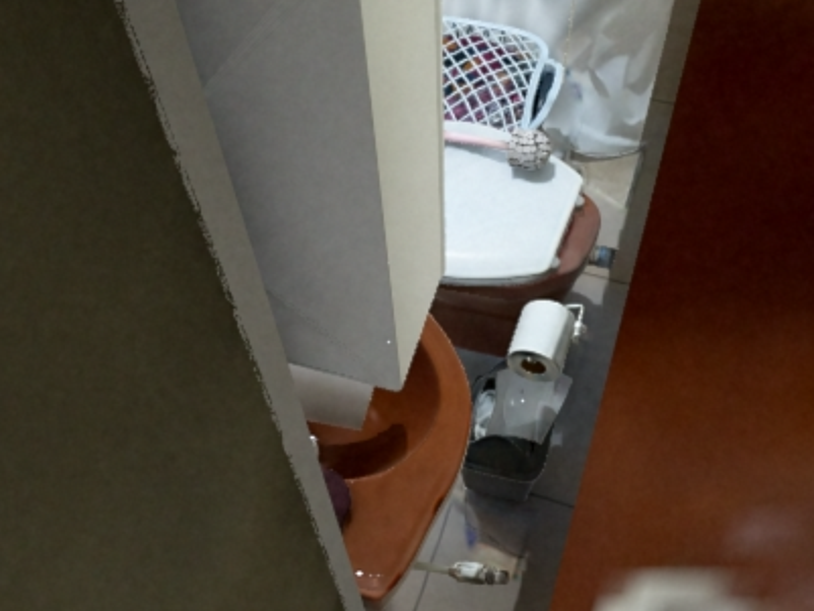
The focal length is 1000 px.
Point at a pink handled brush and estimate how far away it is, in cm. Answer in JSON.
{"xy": [534, 149], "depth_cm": 188.7}
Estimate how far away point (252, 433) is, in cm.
62.4
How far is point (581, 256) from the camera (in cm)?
189.5
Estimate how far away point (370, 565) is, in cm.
120.8
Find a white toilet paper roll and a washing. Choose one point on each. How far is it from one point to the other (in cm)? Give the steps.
White toilet paper roll: pixel (549, 340), depth ≈ 161.8 cm
Washing: pixel (465, 65), depth ≈ 223.9 cm
Offset in the image plane ≈ 62.8 cm
Depth offset = 223.9 - 161.8 = 62.1 cm
Straight-line distance = √(offset in the image plane² + depth offset²) = √(62.8² + 62.1²) = 88.3 cm
